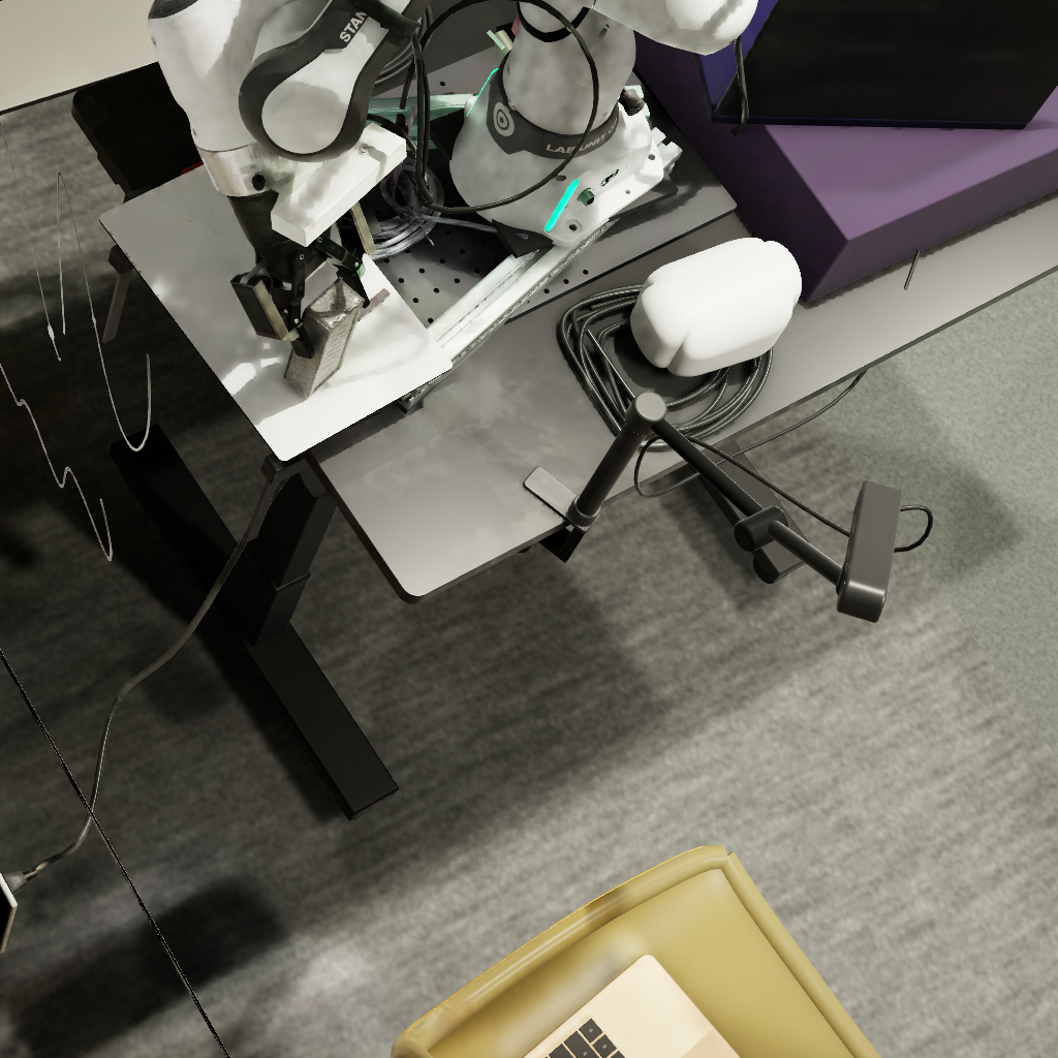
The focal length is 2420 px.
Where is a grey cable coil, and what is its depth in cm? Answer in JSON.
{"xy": [408, 193], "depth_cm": 239.3}
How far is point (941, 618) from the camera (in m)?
3.451
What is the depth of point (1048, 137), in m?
2.534
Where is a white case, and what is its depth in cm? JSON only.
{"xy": [737, 319], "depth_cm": 234.2}
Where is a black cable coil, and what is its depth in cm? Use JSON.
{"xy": [625, 289], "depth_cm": 242.6}
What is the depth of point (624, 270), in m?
2.454
